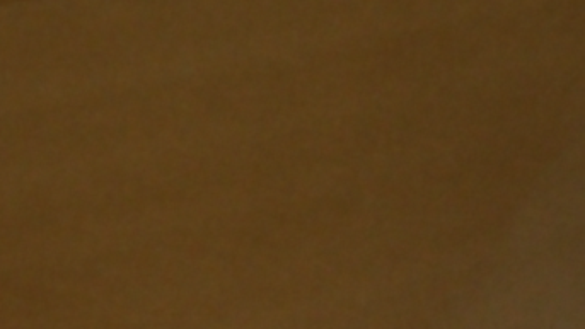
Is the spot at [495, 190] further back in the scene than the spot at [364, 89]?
yes
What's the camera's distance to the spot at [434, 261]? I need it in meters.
Somewhere near 0.198m.
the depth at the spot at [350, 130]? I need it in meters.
About 0.156m from the camera.
